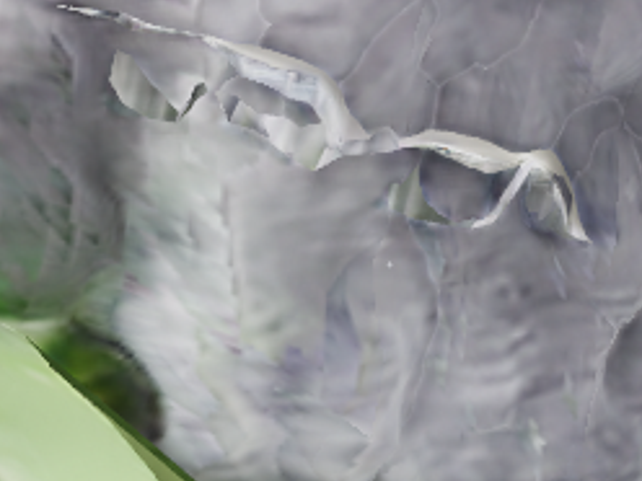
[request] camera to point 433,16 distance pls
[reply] 5 feet.
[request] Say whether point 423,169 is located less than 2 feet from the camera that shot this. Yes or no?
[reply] No.
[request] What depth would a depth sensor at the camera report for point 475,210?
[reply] 5 feet.
